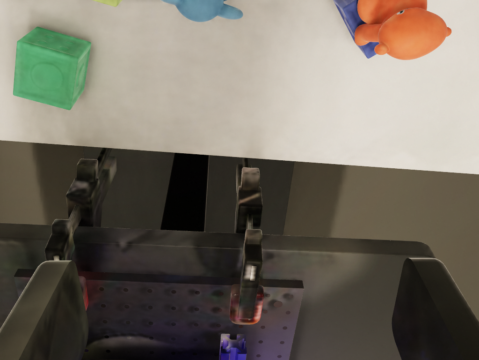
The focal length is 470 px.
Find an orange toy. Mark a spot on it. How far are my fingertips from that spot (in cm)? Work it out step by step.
Where the fingertips would meet: pixel (241, 276), depth ≈ 10.2 cm
Orange toy: pixel (403, 22), depth ≈ 35.4 cm
Forward = object depth - fingertip depth = 35.4 - 10.2 = 25.2 cm
Right of the fingertips ≈ 12.3 cm
Down from the fingertips ≈ -13.9 cm
Straight-line distance = √(forward² + right² + down²) = √(25.2² + 12.3² + (-13.9)²) = 31.3 cm
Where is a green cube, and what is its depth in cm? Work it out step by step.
Pixel: (56, 76)
Edge pixels: (15, 58), (86, 77)
Span in the image = √((86 - 15)² + (77 - 58)²) = 73 px
Real span ≈ 7.3 cm
Distance = focal length · real span / span in the image = 470 · 7.3 / 73 = 47.0 cm
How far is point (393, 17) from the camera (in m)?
0.36
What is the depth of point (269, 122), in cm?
52.7
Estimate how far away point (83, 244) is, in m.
0.48
